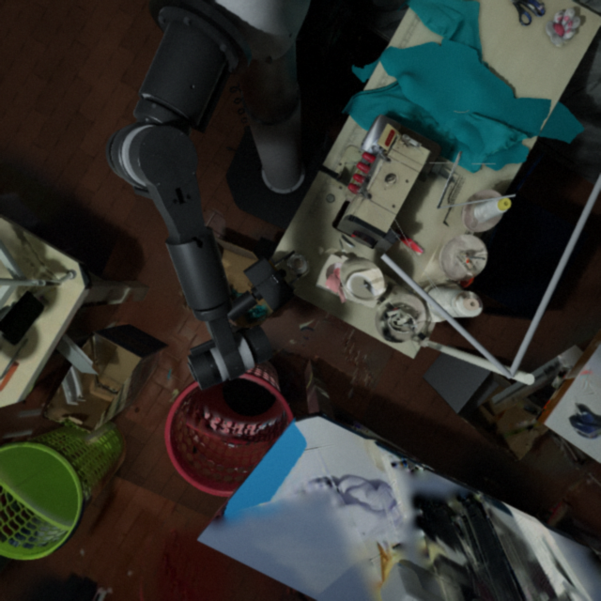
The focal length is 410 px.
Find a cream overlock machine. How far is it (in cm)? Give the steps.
Position in the image: (370, 197)
Endpoints: (367, 234), (409, 142)
Apparent size = sqrt((409 - 367)^2 + (234 - 142)^2) = 101 px
Physical size ≈ 26.2 cm
Depth = focal length * physical size / apparent size = 410 * 26.2 / 101 = 106.4 cm
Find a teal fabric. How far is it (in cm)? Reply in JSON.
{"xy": [425, 65], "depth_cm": 127.8}
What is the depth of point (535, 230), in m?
1.633
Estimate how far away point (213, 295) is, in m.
0.726
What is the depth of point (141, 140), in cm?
59.9
